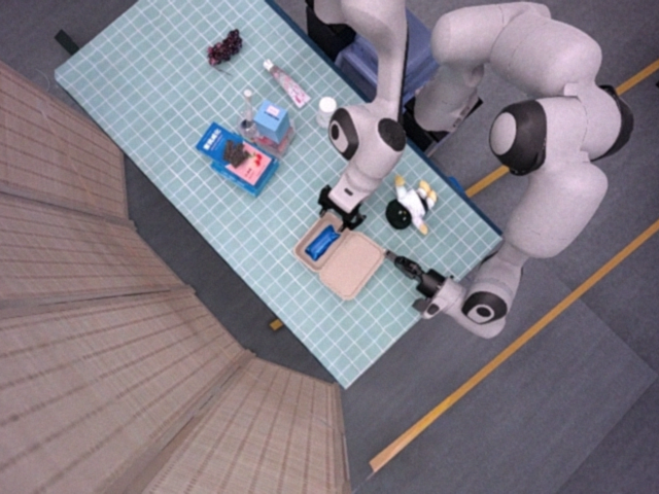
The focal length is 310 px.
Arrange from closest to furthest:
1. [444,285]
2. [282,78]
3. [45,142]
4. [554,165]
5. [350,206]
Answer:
[554,165]
[350,206]
[444,285]
[282,78]
[45,142]

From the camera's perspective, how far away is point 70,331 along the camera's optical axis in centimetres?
81.0

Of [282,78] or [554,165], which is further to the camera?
[282,78]

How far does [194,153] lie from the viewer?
39.85 inches

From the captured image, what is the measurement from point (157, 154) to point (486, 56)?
0.973 m

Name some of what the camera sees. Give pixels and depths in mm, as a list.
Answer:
- dark red grapes (229, 41): 1017 mm
- clear box (279, 150): 960 mm
- floral squeeze tube (299, 100): 1025 mm
- penguin plush toy (402, 216): 956 mm
- small blue box (278, 120): 857 mm

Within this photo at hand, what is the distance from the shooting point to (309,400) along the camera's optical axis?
135.1 centimetres

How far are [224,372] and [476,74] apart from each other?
4.498 ft

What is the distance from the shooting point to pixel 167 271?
1.637 meters

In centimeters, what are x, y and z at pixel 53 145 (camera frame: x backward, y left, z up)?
(-125.9, 113.2, 41.5)

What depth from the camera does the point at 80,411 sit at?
0.669 metres

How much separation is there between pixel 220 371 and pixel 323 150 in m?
0.984

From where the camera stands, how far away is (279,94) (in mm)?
1036

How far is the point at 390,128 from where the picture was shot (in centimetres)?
60.0

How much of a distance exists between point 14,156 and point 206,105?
0.722 meters

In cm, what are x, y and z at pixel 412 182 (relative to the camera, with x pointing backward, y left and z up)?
(-102.1, -27.3, 21.1)

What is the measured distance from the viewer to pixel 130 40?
1039 mm

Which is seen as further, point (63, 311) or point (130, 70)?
point (130, 70)
